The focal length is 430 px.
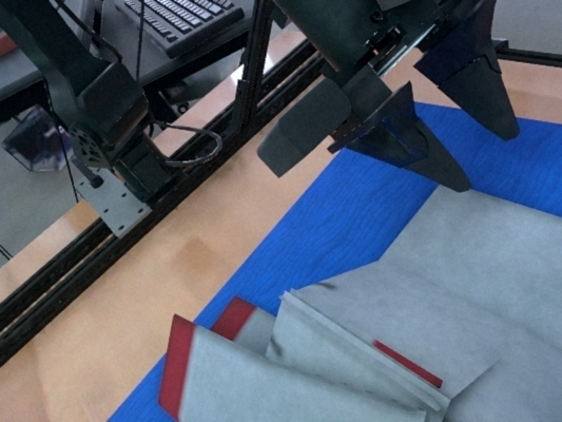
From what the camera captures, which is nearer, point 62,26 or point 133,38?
point 62,26

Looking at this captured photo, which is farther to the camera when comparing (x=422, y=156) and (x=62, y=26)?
(x=62, y=26)

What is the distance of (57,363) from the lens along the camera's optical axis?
0.461 m

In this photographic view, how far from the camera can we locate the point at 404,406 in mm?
164

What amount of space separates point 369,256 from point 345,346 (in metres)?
0.105

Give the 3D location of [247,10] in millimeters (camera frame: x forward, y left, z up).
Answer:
(798, 61, 368)

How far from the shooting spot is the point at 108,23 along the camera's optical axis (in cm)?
105.8

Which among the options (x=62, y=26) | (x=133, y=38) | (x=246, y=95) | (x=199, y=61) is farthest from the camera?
(x=133, y=38)

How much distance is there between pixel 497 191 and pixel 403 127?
0.356 ft

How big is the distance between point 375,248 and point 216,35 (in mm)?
624

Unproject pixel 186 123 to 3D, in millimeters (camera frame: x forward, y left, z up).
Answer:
(688, 149, 137)

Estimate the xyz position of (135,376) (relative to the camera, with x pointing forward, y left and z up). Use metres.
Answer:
(0.408, 0.135, -0.153)

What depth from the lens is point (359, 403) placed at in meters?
0.177

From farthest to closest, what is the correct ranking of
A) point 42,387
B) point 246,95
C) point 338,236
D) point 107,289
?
point 246,95
point 107,289
point 42,387
point 338,236

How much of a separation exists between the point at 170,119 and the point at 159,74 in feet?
2.125

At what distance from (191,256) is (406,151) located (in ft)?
1.029

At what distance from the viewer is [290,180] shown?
49.8 centimetres

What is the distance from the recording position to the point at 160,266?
1.619ft

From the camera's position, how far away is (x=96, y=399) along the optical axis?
0.409 meters

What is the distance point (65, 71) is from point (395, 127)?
1.135 feet

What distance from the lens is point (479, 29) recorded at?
222 mm

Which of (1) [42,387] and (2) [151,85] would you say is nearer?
(1) [42,387]

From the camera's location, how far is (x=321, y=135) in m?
0.187
